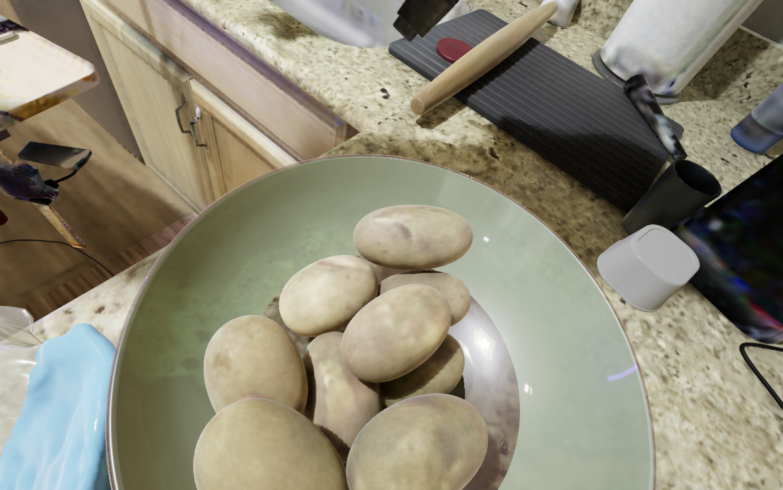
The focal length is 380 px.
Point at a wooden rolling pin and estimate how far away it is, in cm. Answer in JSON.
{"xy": [419, 103], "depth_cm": 46.6}
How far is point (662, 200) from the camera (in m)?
0.412
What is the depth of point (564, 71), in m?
0.653
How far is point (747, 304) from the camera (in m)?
0.398
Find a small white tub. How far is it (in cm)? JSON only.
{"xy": [649, 257], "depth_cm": 38.4}
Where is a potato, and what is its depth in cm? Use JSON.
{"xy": [443, 238], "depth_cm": 27.8}
